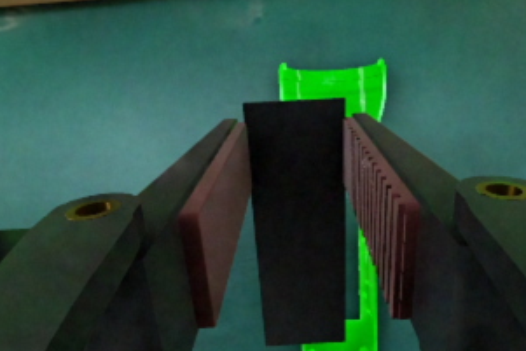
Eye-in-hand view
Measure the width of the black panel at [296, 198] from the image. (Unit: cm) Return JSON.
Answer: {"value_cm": 3.1}
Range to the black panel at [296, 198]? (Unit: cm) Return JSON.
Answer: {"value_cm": 12.9}
